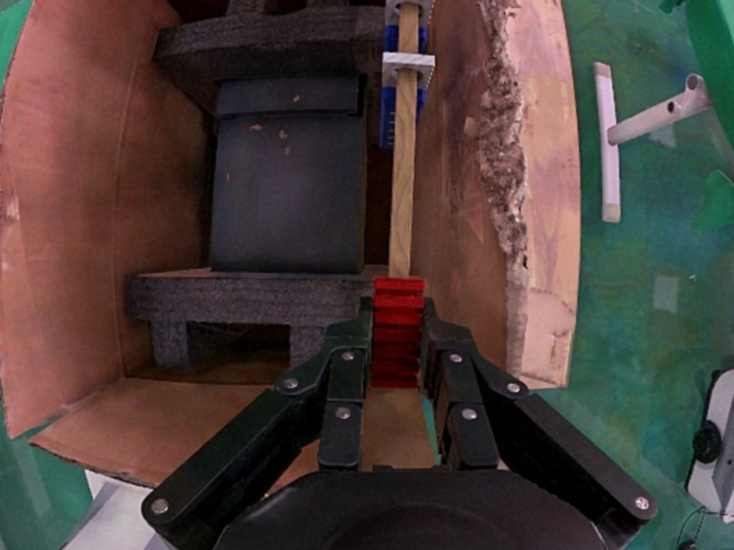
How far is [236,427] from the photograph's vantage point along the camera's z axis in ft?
0.28

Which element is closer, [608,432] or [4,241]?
[4,241]

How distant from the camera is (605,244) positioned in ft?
3.36

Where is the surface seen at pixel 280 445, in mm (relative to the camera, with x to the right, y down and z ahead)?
(-24, 46, 95)

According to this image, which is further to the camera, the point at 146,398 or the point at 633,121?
the point at 633,121

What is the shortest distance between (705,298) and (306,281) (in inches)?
59.16

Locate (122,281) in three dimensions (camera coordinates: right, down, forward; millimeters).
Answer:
(-226, 3, 304)

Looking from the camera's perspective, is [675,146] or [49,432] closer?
[49,432]

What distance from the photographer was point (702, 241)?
3.347 feet

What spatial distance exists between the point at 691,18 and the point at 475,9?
0.73 metres

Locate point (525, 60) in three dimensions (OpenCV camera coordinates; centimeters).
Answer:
(40.6, -56.9, 83.3)

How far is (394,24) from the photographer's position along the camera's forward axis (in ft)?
0.53

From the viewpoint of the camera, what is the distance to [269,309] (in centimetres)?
30.9

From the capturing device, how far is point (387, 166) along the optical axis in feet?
1.99

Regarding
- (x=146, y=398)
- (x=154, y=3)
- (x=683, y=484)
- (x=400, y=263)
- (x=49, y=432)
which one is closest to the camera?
(x=400, y=263)

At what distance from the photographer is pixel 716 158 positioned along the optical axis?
1002mm

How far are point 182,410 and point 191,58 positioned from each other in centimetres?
31.9

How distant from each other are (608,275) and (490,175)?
1107 mm

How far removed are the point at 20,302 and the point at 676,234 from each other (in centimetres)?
156.1

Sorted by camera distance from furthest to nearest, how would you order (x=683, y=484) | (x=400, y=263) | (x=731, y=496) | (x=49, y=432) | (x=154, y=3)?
(x=683, y=484)
(x=731, y=496)
(x=154, y=3)
(x=49, y=432)
(x=400, y=263)

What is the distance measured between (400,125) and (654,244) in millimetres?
1289

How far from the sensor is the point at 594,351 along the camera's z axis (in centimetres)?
104.2

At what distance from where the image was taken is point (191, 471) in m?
0.07
